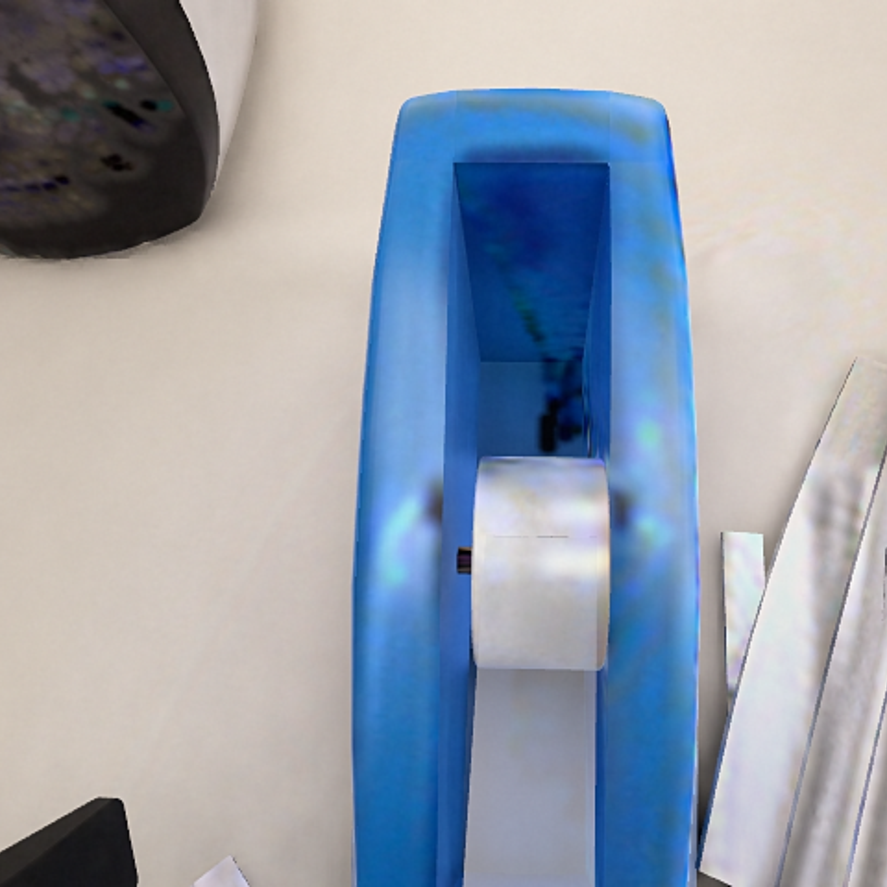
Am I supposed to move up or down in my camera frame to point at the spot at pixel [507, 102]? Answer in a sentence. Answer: It's up.
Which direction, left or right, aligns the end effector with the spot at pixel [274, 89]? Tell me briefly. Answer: Left, I think.
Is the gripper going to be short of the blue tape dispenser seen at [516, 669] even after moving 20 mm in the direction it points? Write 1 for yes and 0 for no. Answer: 1
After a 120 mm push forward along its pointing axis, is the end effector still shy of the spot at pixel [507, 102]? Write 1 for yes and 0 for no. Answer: 0
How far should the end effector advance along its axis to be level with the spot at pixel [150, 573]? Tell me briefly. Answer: The spot at pixel [150, 573]: 127 mm.
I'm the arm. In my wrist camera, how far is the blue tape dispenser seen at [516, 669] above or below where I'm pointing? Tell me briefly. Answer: 3 mm up in the tool frame.
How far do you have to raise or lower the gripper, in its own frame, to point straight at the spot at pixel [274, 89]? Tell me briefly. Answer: Looks like 93 mm up.
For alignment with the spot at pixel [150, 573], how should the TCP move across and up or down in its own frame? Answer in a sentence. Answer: Shift 107 mm left and 34 mm down.
